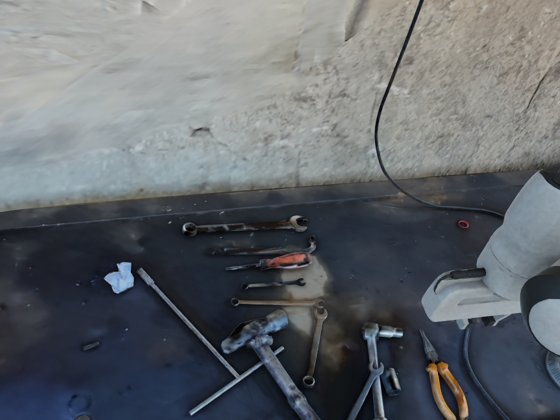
- depth order the combination wrench at (250, 226) vs the chrome ratchet at (371, 333) - farther: The combination wrench.
- the dark grey cable at (390, 83) camera depth: 94.2 centimeters.
- closer one (the surface at (114, 213), the metal hammer at (246, 336)): The metal hammer at (246, 336).
- the surface at (82, 271) camera distance: 93.6 centimeters.
- sensor-to-spanner at (316, 332) distance: 88.5 centimeters.
- depth at the surface at (396, 284): 98.8 centimeters.
- camera proximity the surface at (285, 159) vs the surface at (156, 365): The surface at (156, 365).
- the surface at (167, 407) distance from viewpoint: 76.8 centimeters.
